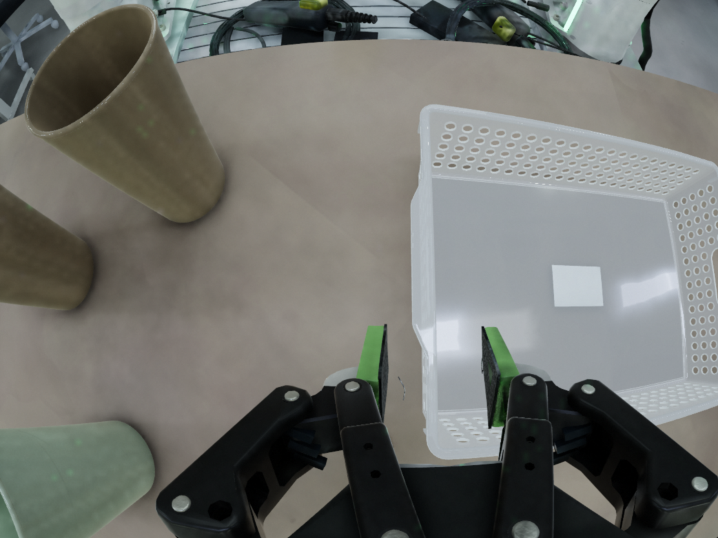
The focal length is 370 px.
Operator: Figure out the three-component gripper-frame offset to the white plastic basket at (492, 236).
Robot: right by 54 mm; up by 11 mm; forward by 145 mm
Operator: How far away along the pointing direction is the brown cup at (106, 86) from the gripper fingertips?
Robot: approximately 55 mm
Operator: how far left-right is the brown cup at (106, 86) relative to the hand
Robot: left by 207 mm
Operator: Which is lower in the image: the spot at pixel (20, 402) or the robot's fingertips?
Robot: the spot at pixel (20, 402)
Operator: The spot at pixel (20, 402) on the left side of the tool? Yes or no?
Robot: yes
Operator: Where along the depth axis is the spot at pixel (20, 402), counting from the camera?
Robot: approximately 196 mm
